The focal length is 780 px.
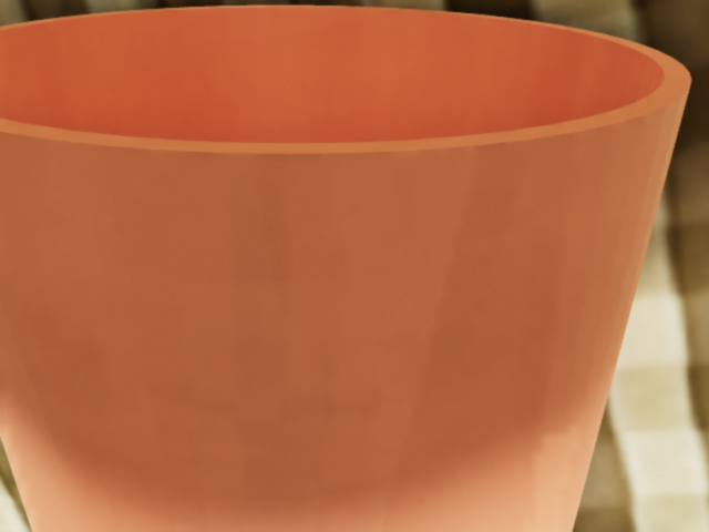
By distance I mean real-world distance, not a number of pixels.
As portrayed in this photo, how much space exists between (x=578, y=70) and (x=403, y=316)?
47mm

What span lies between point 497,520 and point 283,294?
0.098 ft

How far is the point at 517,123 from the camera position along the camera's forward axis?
9.0cm

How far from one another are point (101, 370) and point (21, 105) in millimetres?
42

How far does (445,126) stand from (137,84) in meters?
0.037

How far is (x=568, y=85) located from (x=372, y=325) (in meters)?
0.048

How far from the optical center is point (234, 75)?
9.9 centimetres

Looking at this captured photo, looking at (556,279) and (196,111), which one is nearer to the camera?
(556,279)

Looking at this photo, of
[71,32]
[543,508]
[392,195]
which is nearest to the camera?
[392,195]

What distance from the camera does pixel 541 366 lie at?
2.15 inches

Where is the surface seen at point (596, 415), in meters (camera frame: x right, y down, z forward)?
(0.020, 0.013, 0.066)

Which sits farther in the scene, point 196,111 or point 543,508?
point 196,111

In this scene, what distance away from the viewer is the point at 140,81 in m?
0.093

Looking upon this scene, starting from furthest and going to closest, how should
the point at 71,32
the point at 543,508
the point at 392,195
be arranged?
the point at 71,32, the point at 543,508, the point at 392,195

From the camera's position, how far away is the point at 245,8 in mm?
97

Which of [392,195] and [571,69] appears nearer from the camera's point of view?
[392,195]

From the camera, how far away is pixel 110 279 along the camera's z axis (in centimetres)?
4.5

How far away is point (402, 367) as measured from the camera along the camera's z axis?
0.159 ft

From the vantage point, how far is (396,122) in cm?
10.0

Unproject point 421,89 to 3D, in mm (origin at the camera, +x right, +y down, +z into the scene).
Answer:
(8, -22, 98)

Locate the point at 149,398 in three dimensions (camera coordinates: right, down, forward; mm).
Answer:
(-13, 8, 49)

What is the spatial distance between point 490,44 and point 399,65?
0.040ft

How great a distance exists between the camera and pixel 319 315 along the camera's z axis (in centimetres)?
4.5
